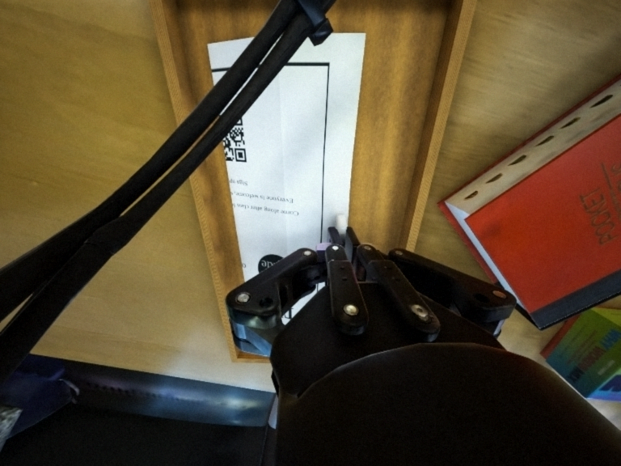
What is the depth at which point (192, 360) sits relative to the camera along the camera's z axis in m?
0.299

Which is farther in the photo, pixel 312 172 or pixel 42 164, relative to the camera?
pixel 42 164

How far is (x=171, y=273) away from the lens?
23.5 cm

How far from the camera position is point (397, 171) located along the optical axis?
0.176 meters

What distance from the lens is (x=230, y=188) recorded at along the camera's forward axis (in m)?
0.183

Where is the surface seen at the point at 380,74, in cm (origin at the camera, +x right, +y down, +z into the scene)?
(5.2, -11.9, 14.8)

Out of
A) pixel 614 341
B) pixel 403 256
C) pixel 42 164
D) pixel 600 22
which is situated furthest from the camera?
pixel 614 341

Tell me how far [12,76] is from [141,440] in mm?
1352

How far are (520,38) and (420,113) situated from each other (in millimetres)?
82

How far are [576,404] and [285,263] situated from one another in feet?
0.317

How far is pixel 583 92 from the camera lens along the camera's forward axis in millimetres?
156

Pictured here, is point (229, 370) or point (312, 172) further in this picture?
point (229, 370)

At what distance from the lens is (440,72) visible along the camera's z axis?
140 mm

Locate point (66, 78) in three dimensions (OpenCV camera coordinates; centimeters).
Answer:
(-19.7, -12.4, 16.0)

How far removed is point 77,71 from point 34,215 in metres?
0.161

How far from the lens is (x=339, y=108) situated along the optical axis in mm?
138

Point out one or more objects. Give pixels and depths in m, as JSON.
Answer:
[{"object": "wooden tray wall", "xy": [438, 99], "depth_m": 0.141}]

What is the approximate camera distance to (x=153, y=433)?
89.3 cm
